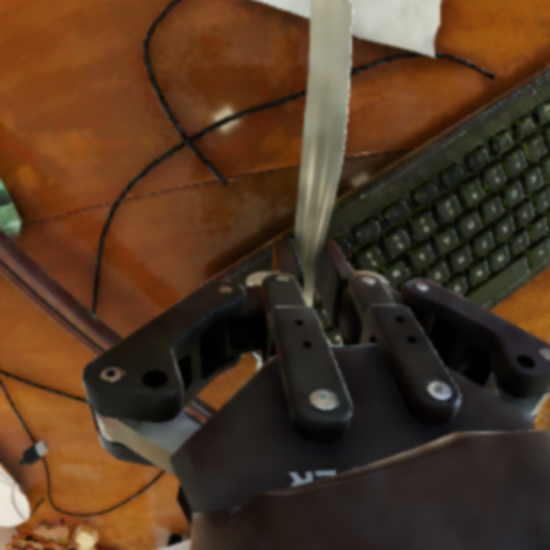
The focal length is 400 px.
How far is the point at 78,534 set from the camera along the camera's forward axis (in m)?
0.368

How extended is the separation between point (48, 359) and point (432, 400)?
0.283 meters

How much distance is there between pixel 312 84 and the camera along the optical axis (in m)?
0.138

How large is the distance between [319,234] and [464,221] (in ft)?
0.392

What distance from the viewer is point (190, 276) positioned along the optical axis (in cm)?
24.5

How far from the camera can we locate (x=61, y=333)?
0.840 feet

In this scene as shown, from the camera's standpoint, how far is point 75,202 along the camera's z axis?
215mm

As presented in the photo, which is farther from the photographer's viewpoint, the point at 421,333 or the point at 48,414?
the point at 48,414

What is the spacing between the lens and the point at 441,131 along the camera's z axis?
0.219m

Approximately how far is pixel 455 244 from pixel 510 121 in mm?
85

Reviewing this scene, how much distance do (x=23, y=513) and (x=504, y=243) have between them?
52.8 centimetres

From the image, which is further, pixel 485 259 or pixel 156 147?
pixel 485 259

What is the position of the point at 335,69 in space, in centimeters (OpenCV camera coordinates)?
(2.4, -7.7, 13.6)

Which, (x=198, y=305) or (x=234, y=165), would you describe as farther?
(x=234, y=165)

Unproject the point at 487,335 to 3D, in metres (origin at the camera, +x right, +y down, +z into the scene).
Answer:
(0.063, 0.018, 0.106)

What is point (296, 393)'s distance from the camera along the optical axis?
0.249 ft

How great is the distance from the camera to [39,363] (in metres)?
0.267
